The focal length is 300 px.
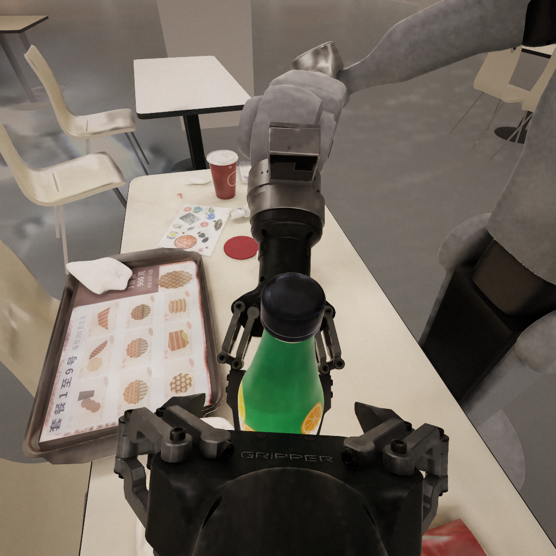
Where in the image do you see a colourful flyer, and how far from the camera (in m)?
(203, 238), 0.804 m

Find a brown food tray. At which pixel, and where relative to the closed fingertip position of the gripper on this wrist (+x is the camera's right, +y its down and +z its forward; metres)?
(48, 450), offset (-0.340, 0.170, 0.229)

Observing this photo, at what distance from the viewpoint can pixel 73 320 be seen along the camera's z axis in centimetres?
60.9

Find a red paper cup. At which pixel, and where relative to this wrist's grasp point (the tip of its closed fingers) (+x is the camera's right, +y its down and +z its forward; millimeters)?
(223, 179), offset (-161, -370, 669)

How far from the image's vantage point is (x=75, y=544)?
2.046ft

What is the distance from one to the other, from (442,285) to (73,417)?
0.730 m

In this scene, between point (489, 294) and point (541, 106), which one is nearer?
point (541, 106)

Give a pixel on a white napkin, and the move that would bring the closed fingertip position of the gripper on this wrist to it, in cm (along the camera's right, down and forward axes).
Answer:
(113, 269), offset (-36.3, -10.3, 44.8)

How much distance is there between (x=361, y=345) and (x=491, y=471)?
0.864ft

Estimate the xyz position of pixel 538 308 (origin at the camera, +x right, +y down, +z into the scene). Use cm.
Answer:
(40.8, 4.8, 47.6)

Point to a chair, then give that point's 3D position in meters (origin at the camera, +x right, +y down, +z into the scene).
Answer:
[82,183], at (-1.028, -0.499, 1.602)

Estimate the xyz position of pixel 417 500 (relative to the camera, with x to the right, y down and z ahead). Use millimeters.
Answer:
(45, 71, 98)

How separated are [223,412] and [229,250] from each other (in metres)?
0.402

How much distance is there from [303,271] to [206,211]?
688mm

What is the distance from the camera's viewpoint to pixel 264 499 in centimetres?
6.8

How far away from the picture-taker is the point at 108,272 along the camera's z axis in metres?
0.658

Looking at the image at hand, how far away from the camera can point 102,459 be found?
0.447 meters

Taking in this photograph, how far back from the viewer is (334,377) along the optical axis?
0.550 metres

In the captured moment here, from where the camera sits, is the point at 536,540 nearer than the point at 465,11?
Yes

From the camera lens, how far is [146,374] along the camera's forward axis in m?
0.533

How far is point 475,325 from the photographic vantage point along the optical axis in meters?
0.566

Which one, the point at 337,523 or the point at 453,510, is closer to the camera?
the point at 337,523
